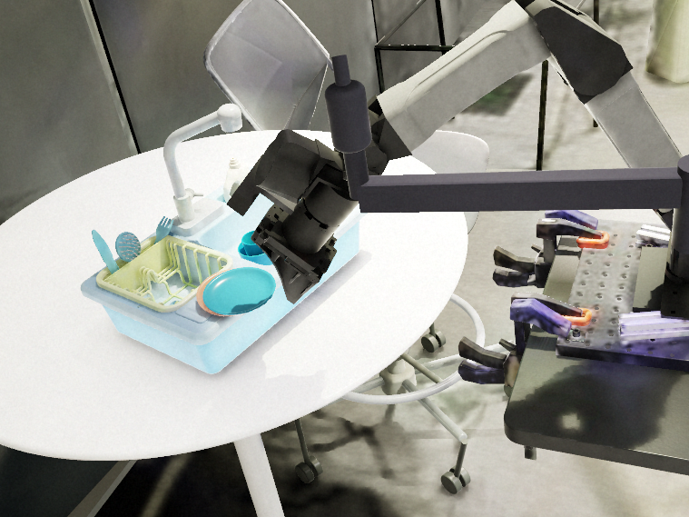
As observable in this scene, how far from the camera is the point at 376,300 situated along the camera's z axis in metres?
1.330

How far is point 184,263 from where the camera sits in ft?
4.476

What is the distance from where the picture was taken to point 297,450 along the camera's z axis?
2.584 metres

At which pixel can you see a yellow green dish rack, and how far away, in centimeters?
(144, 266), 134.5 centimeters

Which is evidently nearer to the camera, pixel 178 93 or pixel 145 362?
pixel 145 362

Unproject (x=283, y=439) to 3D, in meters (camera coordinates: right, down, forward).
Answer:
(-0.180, 0.535, 2.629)

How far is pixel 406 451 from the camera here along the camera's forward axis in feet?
8.273

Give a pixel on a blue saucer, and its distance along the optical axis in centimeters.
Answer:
(249, 297), 119.8 centimeters

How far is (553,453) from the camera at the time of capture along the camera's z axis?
2438 millimetres

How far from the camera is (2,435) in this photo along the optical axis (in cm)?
119.9

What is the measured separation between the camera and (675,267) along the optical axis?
1.193 meters

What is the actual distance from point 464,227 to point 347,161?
747mm

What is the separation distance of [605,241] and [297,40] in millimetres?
1156

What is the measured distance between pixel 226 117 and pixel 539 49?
460 mm

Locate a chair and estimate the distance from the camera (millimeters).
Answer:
(270,60), 2127 millimeters

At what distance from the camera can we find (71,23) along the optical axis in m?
2.210

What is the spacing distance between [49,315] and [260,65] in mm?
888

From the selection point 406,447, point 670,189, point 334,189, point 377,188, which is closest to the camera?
point 670,189

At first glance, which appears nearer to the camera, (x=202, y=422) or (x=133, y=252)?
(x=202, y=422)

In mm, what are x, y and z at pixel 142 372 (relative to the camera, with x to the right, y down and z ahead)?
(-291, 163, 1270)
